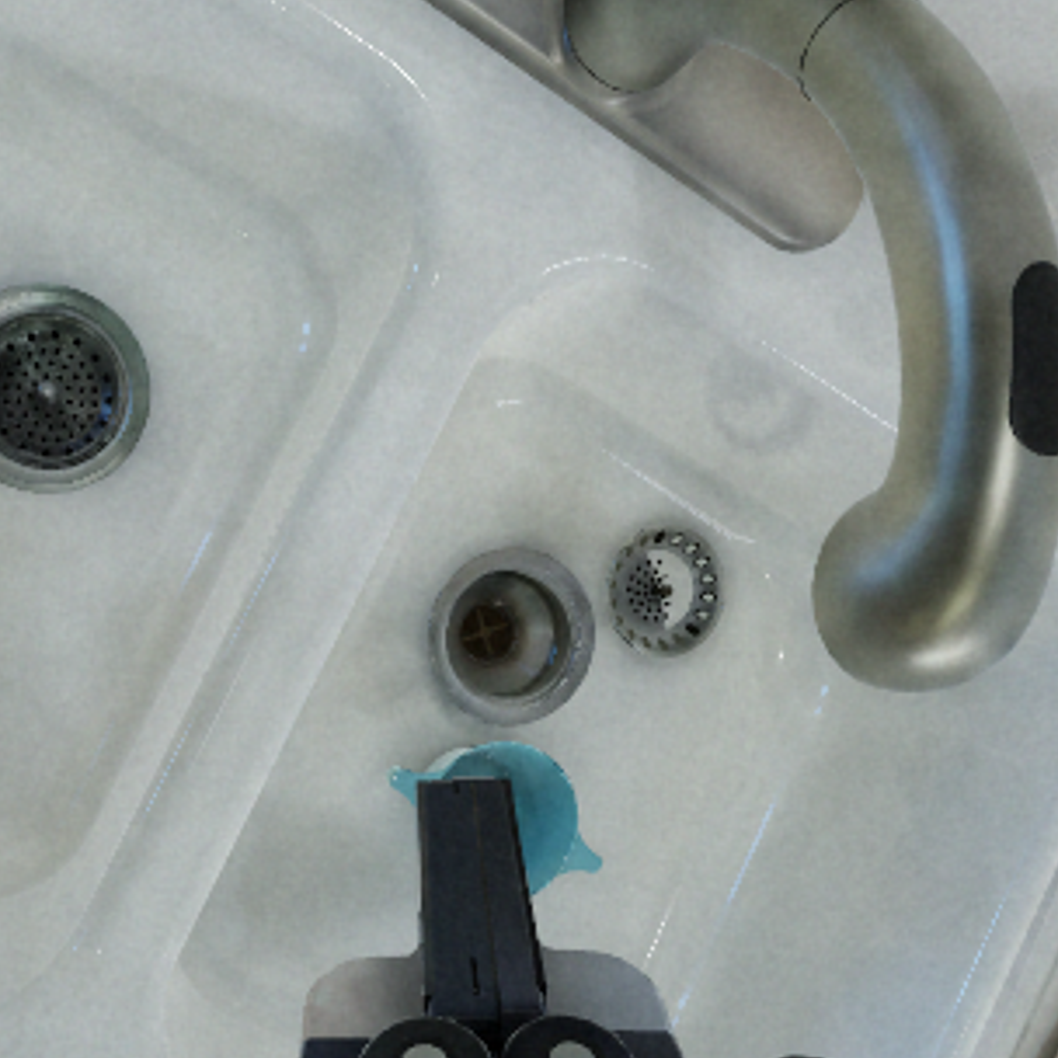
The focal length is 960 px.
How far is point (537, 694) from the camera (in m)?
0.637
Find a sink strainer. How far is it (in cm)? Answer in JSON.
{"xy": [638, 617], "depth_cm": 64.1}
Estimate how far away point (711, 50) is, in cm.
39.2
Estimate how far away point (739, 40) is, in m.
0.290
